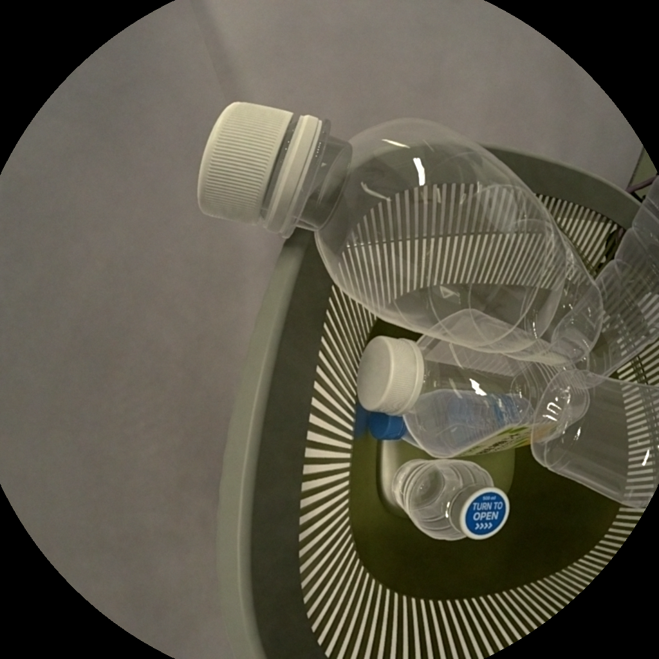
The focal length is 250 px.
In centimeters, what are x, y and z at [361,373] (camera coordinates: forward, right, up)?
(13.8, 1.8, -2.5)

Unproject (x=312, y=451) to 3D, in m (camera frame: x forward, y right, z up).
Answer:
(0.318, -0.024, -0.169)

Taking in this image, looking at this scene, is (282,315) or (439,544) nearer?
(282,315)

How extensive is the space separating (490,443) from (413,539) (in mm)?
146

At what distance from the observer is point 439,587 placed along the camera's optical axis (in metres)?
0.086

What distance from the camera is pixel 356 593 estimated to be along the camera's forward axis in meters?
0.068

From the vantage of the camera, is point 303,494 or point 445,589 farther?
point 445,589

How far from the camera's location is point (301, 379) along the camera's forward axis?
59 mm

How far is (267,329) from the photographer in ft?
0.164

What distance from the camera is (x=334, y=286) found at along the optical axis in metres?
0.100

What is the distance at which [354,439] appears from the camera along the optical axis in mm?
142

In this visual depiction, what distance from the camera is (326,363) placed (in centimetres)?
38.1

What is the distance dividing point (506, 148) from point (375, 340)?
0.130 metres

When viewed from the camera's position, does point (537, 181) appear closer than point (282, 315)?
No

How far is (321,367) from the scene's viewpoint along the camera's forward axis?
87mm

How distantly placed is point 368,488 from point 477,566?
0.406ft

